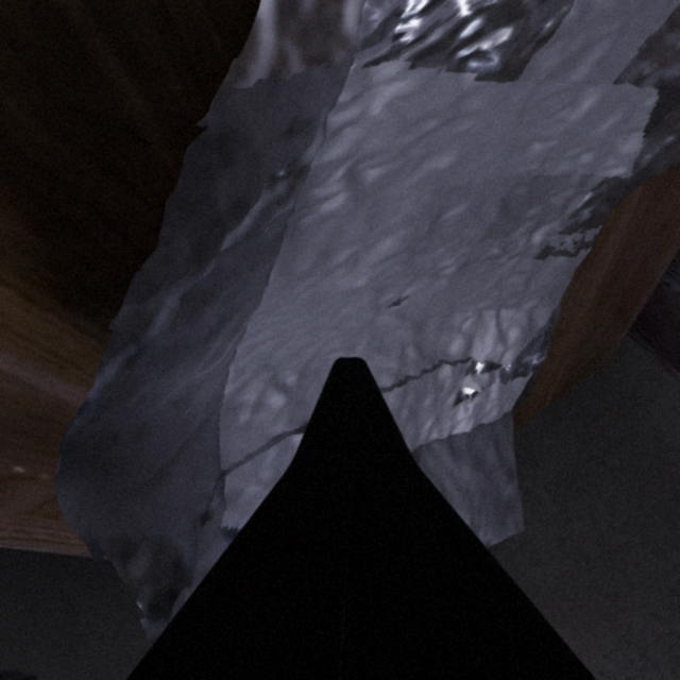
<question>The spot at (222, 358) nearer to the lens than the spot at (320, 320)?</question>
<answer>Yes.</answer>
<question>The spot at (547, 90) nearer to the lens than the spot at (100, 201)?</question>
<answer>Yes.</answer>
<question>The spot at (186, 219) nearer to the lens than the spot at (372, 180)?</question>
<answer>Yes.</answer>
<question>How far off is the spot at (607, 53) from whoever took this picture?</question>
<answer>The range from the camera to the spot at (607, 53) is 16.0cm.</answer>
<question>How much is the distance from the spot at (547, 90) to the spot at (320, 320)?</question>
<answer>The vector from the spot at (547, 90) to the spot at (320, 320) has a length of 9.3cm.</answer>
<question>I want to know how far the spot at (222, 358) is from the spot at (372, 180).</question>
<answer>Straight-line distance, the spot at (222, 358) to the spot at (372, 180): 6.3cm.</answer>
